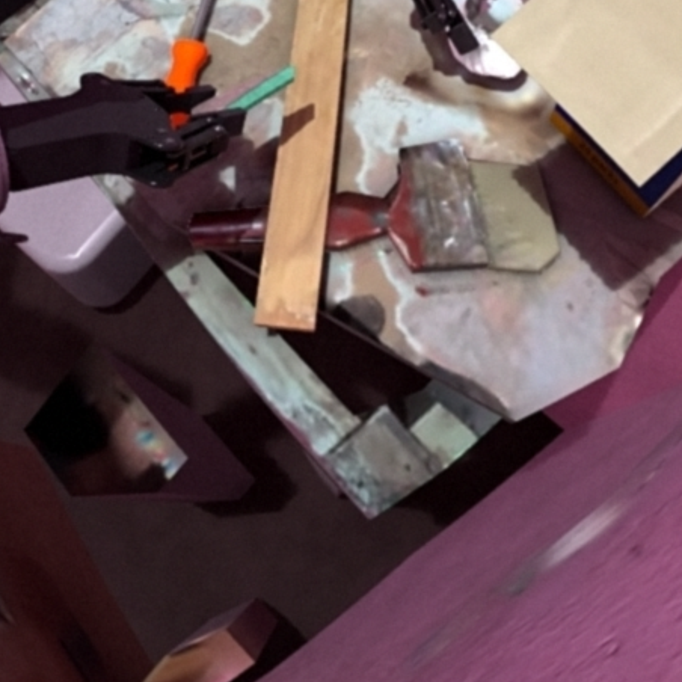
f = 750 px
Q: Please verify whether the lens is less than 120 centimeters from the long wooden batten at (311, 95).
A: Yep
Q: Please verify whether the lens is less than 24 centimeters from the red handled paint brush at (430, 198).
A: Nope
Q: Please verify whether the lens is less than 100 centimeters from the point at (323, 12).
A: Yep
